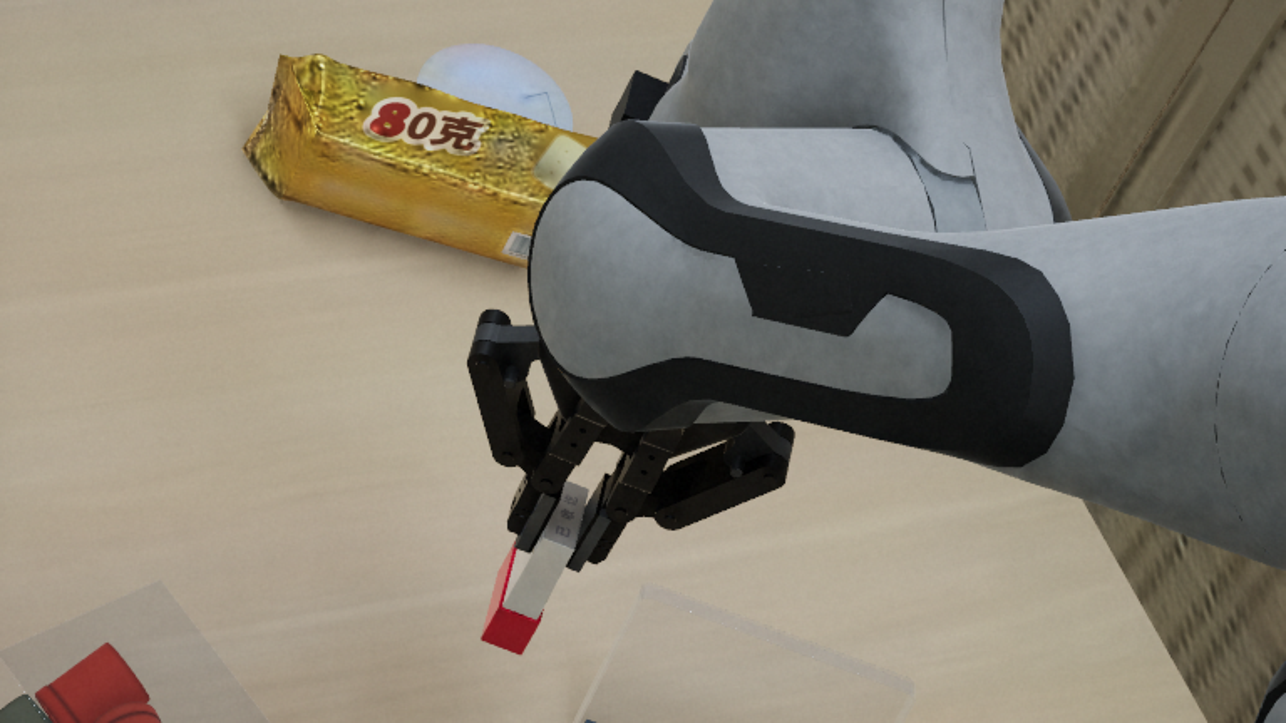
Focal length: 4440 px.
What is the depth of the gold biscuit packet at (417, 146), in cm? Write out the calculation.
True size ≈ 6.9 cm
Endpoints: (393, 230), (435, 88)
Size in the image = sqrt((435 - 393)^2 + (230 - 88)^2) = 148 px
Distance = focal length * true size / size in the image = 4440 * 6.9 / 148 = 207.0 cm
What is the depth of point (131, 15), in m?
2.070
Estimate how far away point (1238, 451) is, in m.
1.223
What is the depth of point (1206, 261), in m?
1.249
